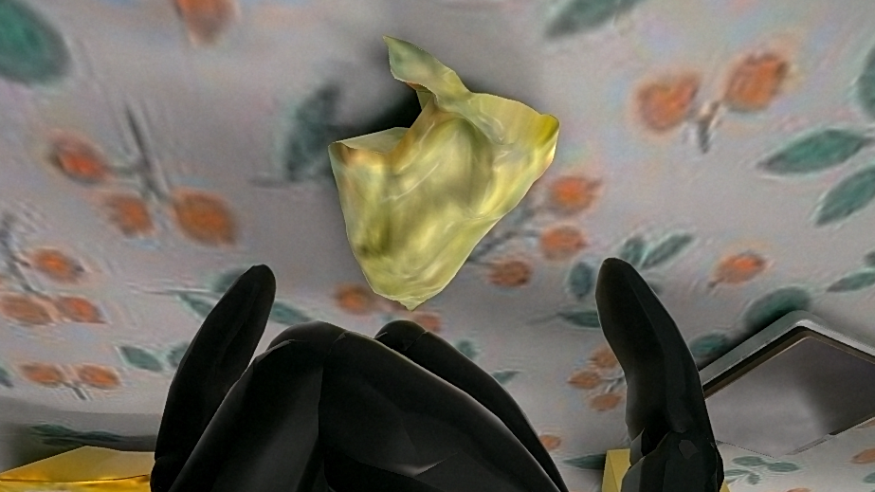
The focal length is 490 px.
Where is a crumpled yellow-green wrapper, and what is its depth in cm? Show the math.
Position in the image: (396, 235)
Opposite edges: (340, 141), (496, 221)
Apparent span = sqrt((496 - 340)**2 + (221 - 141)**2) = 175 px
Actual span ~ 6.1 cm
Depth = focal length * actual span / apparent span = 490 * 6.1 / 175 = 17.1 cm
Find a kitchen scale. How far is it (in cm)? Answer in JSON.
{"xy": [802, 373], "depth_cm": 25.0}
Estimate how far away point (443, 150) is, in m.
0.160
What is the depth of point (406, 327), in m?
0.098
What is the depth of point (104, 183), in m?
0.196
